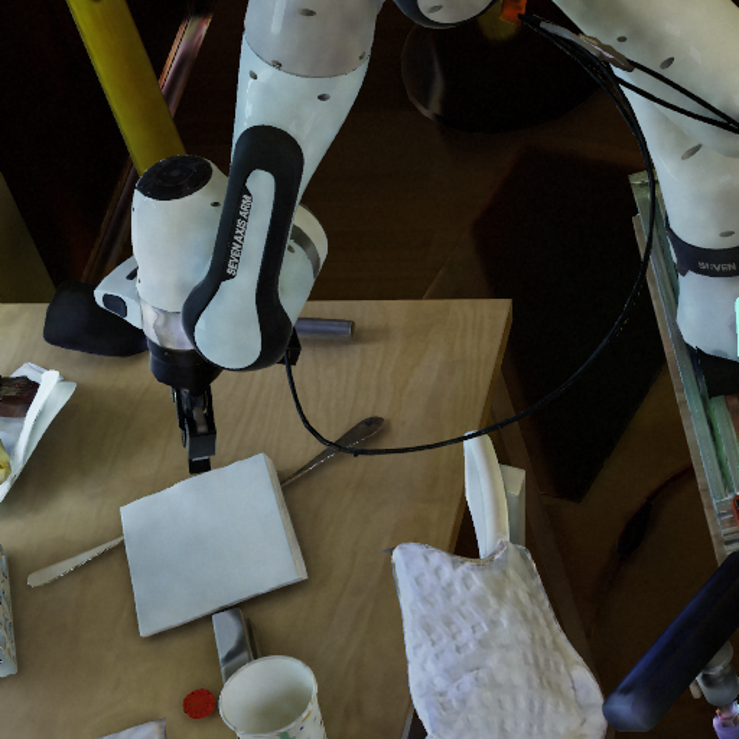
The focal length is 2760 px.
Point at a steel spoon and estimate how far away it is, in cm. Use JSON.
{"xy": [54, 570], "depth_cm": 276.6}
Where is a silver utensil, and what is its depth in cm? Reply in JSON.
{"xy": [361, 427], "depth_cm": 279.1}
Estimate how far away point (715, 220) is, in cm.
255.5
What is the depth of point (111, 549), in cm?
277.1
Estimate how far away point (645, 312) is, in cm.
384.7
